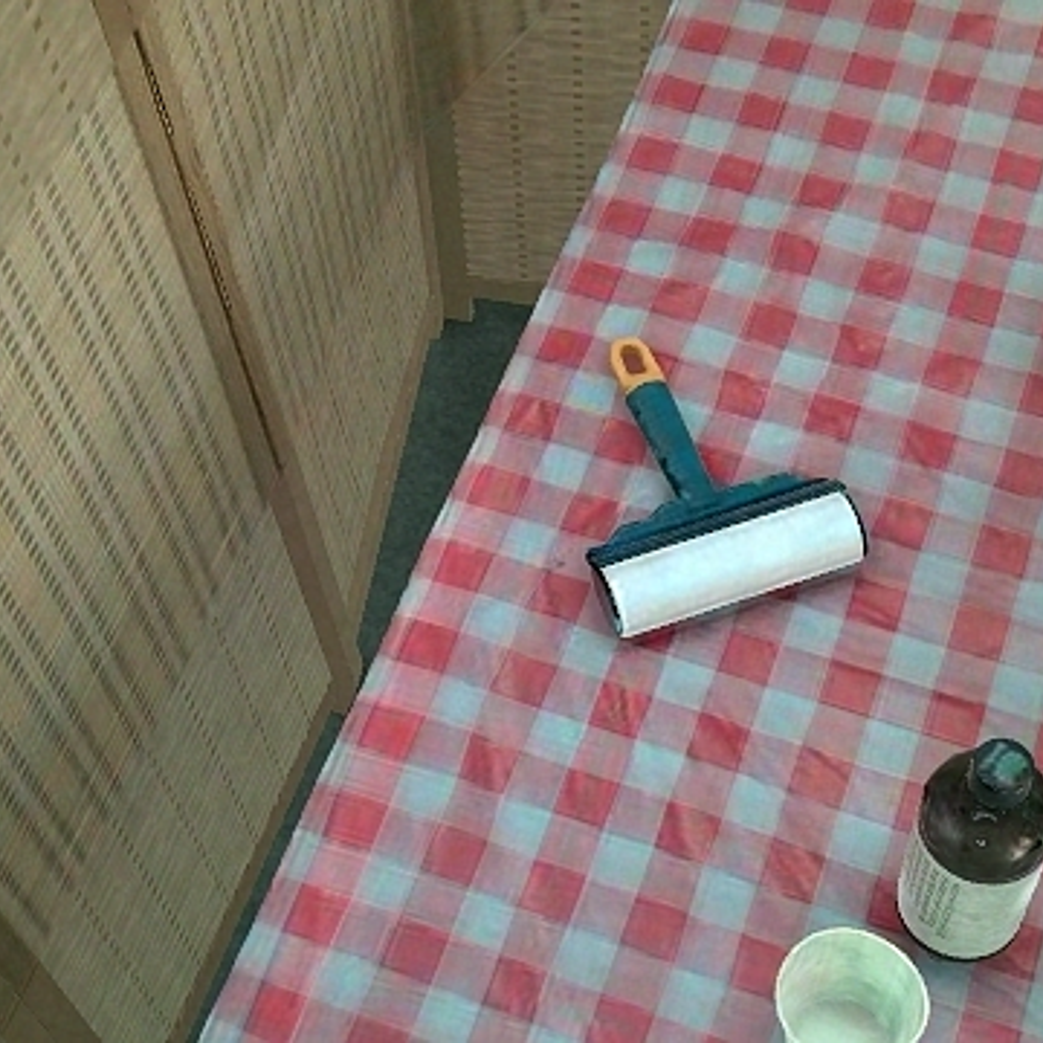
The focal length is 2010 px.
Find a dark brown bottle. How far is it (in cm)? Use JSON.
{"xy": [992, 861], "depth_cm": 96.7}
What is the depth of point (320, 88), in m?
1.70
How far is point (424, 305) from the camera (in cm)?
221.5
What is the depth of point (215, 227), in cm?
147.6
